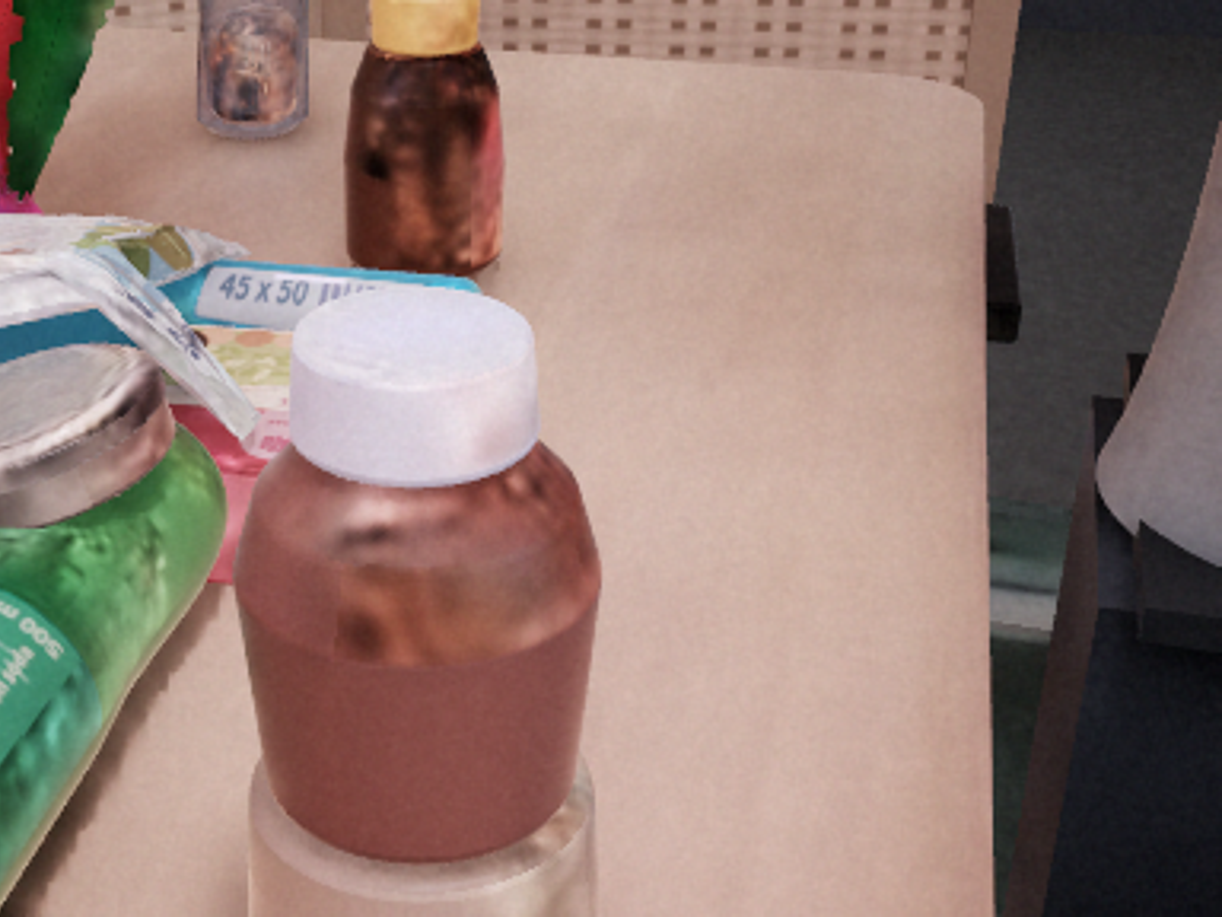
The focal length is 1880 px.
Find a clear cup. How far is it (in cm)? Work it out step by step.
Position in the image: (230, 81)
Endpoints: (197, 70), (308, 70)
Span in pixels = 308 - 197 = 111 px
Real span ≈ 5.2 cm
Distance = focal length * real span / span in pixels = 1880 * 5.2 / 111 = 88.1 cm
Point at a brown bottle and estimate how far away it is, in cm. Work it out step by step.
Position in the image: (434, 199)
Endpoints: (343, 160), (505, 160)
Span in pixels = 505 - 343 = 162 px
Real span ≈ 6.1 cm
Distance = focal length * real span / span in pixels = 1880 * 6.1 / 162 = 70.8 cm
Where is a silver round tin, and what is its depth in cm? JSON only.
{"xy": [36, 511], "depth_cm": 42.9}
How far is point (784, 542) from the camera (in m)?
0.539
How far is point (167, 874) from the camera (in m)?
0.412
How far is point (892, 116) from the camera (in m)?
0.905
